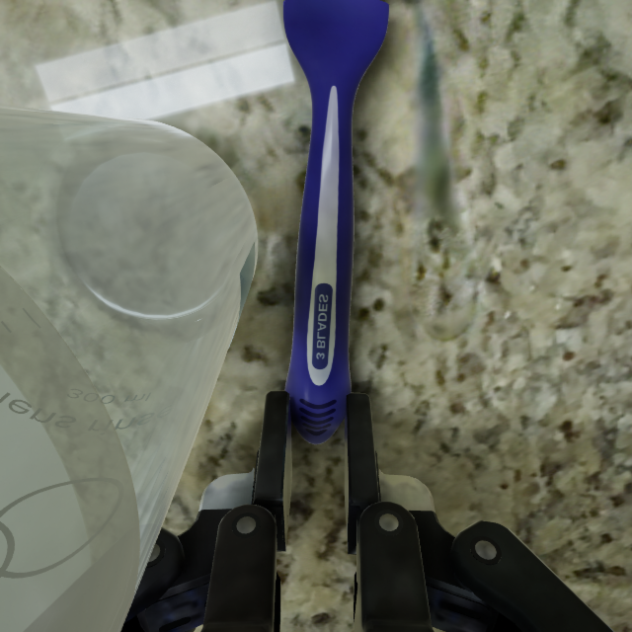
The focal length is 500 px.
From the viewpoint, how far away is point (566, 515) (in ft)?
0.544

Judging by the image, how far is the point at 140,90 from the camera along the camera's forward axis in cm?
12.1

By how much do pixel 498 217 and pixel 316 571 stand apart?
0.434ft

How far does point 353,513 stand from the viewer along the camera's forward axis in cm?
11.1

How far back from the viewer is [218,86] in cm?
12.0

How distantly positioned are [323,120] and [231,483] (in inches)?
3.27

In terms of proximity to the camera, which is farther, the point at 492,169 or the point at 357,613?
the point at 492,169

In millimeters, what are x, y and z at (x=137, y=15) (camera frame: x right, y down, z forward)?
(-41, -70, 115)

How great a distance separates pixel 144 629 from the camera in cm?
10.2

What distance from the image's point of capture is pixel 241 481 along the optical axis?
0.116 metres

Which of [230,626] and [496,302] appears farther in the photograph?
[496,302]

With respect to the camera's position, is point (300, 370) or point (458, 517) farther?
point (458, 517)

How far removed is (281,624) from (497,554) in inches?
4.76

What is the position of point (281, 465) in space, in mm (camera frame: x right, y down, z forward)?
(-8, 35, 116)

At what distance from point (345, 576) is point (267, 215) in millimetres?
128

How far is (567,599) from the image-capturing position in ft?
0.288

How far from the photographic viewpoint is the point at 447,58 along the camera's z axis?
0.389 ft
